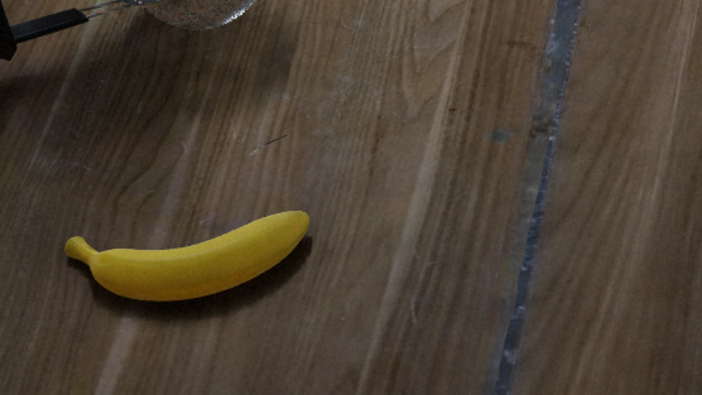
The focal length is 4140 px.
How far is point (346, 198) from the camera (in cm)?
300.0
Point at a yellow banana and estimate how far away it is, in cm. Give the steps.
Pixel: (274, 231)
Edges: (92, 272), (292, 248)
Apparent size = √((292 - 92)² + (272 - 248)²) = 201 px
Real size ≈ 14.3 cm
Distance from the camera = focal length · real size / apparent size = 4140 · 14.3 / 201 = 294.5 cm
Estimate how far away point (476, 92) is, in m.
3.12
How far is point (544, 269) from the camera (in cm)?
293.8
